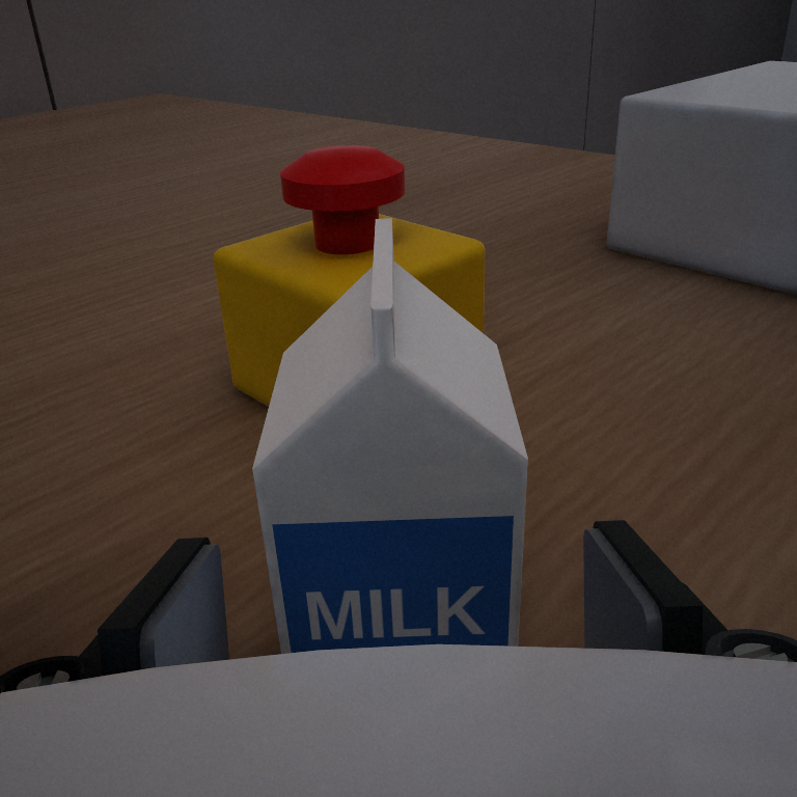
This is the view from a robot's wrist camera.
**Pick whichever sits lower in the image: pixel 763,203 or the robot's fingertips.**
the robot's fingertips

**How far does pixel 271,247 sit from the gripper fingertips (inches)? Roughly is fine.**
6

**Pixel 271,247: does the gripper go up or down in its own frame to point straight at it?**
up

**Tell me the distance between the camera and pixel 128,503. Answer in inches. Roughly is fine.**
9

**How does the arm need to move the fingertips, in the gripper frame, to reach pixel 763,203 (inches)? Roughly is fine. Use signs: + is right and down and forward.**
[+6, -4, +8]

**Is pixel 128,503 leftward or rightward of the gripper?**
left

